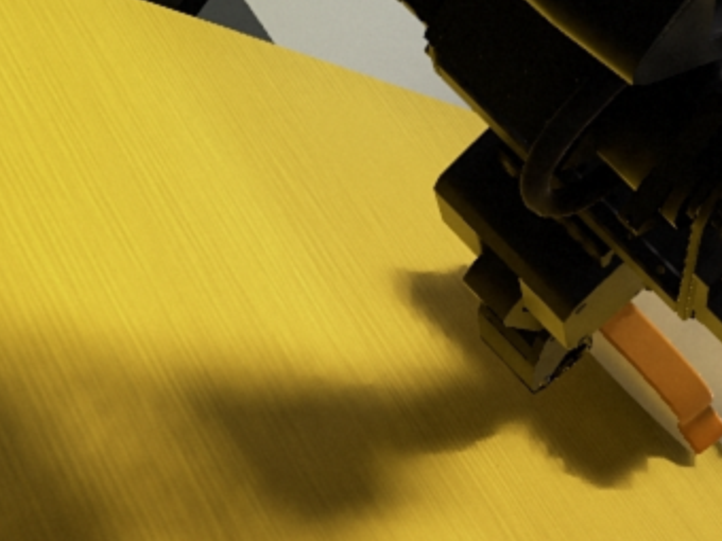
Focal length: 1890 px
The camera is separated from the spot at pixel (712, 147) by 39.7 centimeters.
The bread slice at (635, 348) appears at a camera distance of 64.6 centimeters.
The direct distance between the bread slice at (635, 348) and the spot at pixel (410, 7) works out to 24.4 centimeters.
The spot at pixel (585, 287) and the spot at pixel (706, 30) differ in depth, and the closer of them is the spot at pixel (706, 30).
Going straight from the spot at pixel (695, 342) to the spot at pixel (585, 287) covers 27.0 centimeters.
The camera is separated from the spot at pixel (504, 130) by 49.0 centimeters.
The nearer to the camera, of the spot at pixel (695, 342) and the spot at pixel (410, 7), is the spot at pixel (410, 7).
